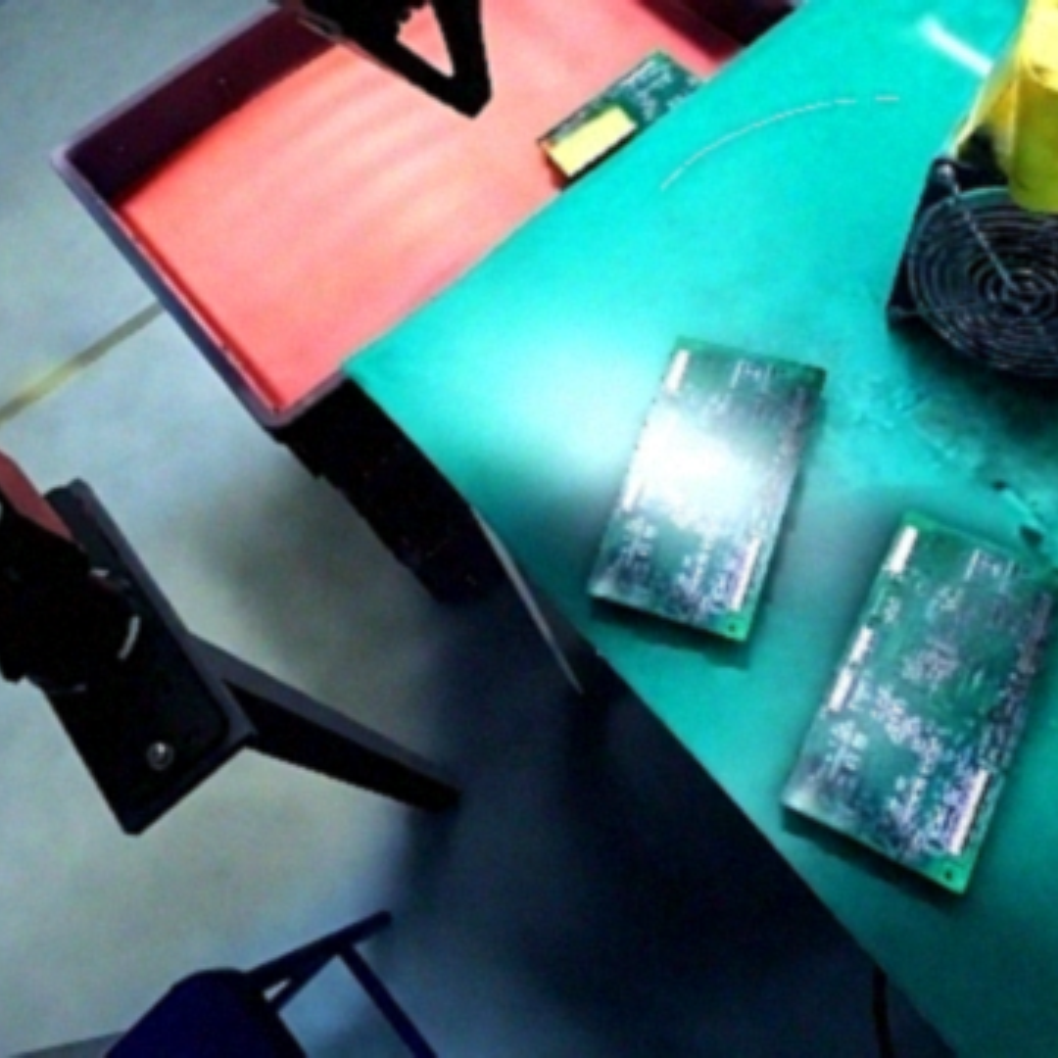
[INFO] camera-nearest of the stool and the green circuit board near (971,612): The green circuit board
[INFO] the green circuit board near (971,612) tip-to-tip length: 163 millimeters
